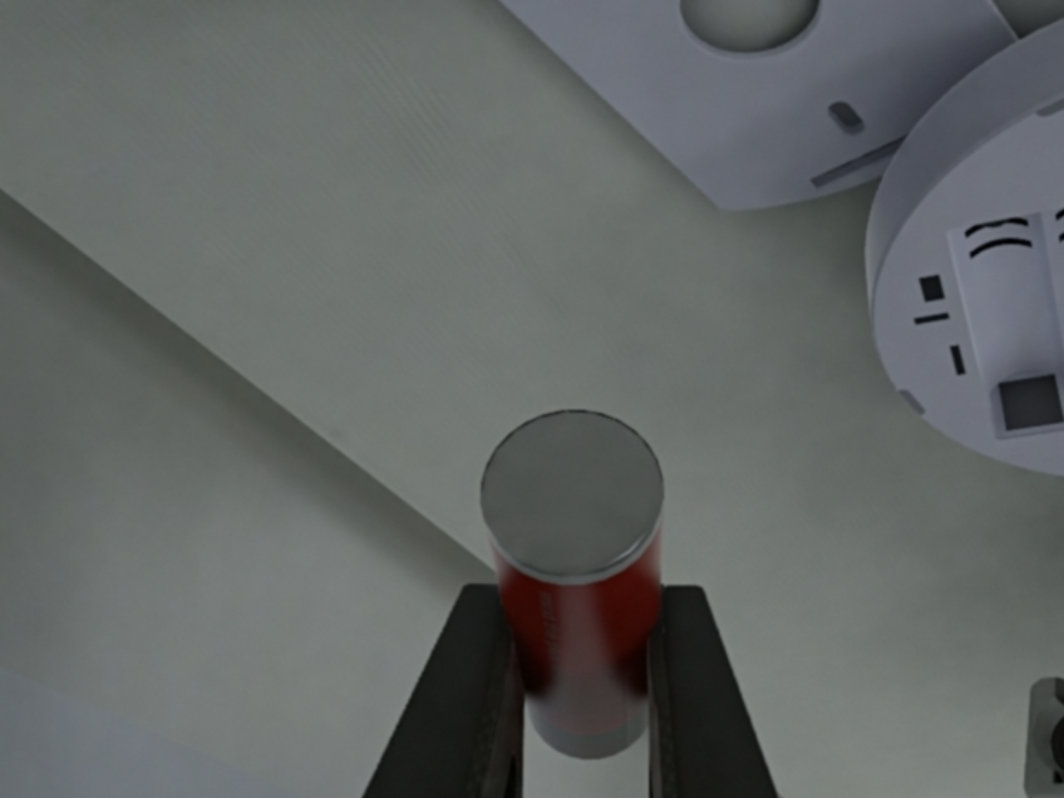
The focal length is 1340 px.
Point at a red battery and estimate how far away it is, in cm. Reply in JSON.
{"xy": [591, 528], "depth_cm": 9.9}
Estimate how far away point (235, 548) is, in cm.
33.3
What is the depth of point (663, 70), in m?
0.218
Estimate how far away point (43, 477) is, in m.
0.284
